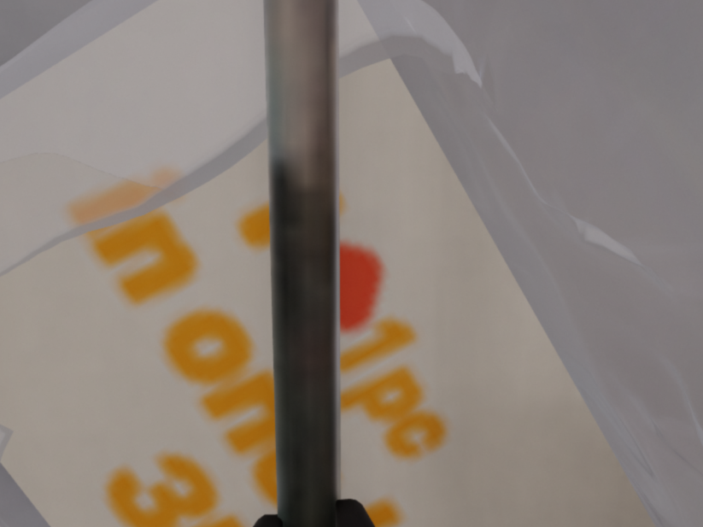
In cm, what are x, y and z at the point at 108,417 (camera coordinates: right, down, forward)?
(-4.7, 3.0, 16.6)

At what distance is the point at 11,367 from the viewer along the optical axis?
16.3cm

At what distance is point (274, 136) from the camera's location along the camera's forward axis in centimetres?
9.8

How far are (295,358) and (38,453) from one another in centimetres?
8.8

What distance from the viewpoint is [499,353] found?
0.554 feet

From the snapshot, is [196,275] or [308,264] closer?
[308,264]

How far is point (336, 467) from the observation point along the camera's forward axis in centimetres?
10.9

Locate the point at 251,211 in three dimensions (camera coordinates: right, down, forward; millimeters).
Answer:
(-19, -10, 160)

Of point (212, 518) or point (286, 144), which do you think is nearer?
point (286, 144)

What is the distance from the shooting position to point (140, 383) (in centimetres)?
16.5

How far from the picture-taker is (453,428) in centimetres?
17.2

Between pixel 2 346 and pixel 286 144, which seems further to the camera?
pixel 2 346

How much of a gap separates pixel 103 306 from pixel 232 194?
0.107 ft

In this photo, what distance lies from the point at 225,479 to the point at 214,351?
0.03 metres

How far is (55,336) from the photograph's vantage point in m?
0.16

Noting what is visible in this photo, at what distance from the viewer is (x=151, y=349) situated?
0.537ft

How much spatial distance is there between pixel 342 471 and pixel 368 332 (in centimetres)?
2.9

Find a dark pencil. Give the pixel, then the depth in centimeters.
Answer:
[299, 386], 10.3 centimeters
